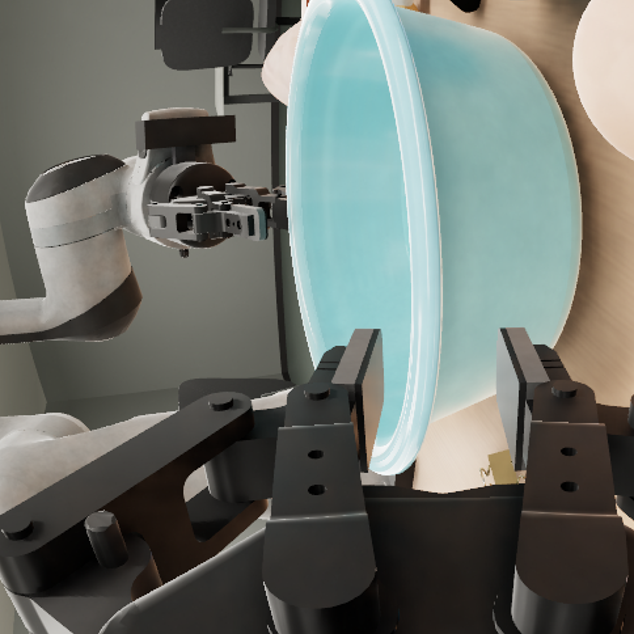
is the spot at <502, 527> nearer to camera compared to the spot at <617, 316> Yes
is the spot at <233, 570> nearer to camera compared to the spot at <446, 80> Yes
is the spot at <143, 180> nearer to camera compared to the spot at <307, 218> No
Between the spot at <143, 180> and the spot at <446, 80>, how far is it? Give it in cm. 38.3
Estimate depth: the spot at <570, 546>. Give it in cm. 5.6
